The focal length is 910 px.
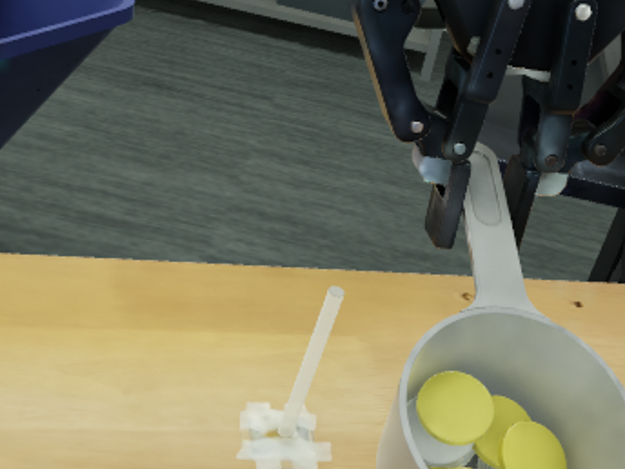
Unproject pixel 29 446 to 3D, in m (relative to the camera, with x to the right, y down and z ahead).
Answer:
(-0.135, 0.101, 0.441)

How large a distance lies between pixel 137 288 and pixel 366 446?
0.565ft

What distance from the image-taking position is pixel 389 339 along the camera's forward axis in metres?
0.553

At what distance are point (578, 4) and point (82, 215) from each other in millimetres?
1682

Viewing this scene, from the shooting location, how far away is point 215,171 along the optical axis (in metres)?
2.133

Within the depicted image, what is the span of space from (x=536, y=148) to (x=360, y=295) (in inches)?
10.06

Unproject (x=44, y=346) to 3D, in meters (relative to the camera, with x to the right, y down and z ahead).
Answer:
(-0.145, 0.060, 0.499)

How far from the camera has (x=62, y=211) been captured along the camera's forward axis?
1.898 metres

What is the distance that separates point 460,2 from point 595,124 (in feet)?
0.284

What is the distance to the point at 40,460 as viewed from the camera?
0.435 meters

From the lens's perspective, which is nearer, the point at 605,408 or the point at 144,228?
the point at 605,408

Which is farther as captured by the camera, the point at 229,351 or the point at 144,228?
the point at 144,228

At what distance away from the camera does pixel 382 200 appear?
7.075 ft

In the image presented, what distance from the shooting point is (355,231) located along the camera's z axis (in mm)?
2026

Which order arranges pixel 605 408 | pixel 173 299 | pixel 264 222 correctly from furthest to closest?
pixel 264 222 → pixel 173 299 → pixel 605 408

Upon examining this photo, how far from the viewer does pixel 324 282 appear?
1.931 feet

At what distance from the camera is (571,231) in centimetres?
219.1
